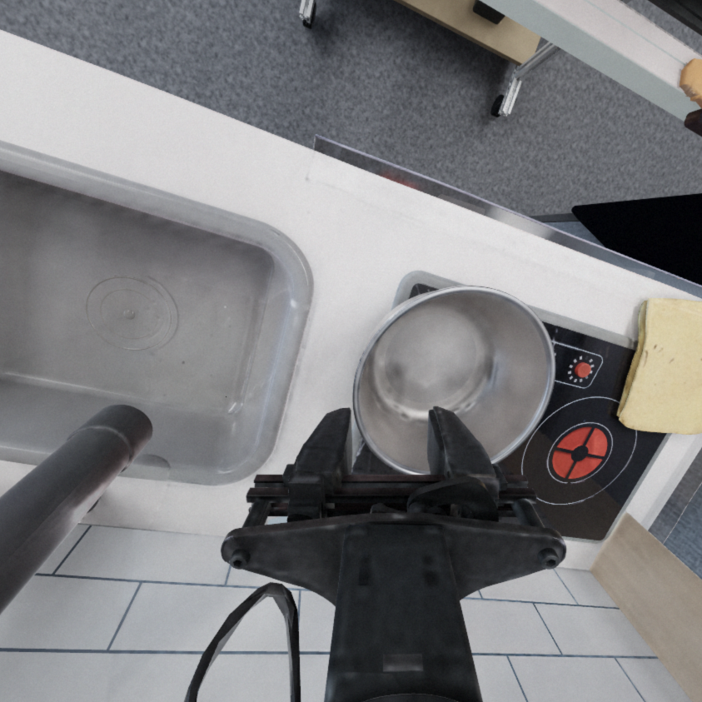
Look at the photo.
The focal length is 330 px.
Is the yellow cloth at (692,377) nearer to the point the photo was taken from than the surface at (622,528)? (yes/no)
Yes
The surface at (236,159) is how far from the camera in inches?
7.2 in
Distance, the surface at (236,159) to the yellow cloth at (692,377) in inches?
14.2 in
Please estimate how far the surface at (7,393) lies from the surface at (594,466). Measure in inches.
18.3 in
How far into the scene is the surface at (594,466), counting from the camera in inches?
10.9 in
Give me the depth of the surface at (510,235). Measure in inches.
8.1 in
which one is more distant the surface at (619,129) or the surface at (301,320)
The surface at (619,129)
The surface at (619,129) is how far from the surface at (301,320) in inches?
41.6 in
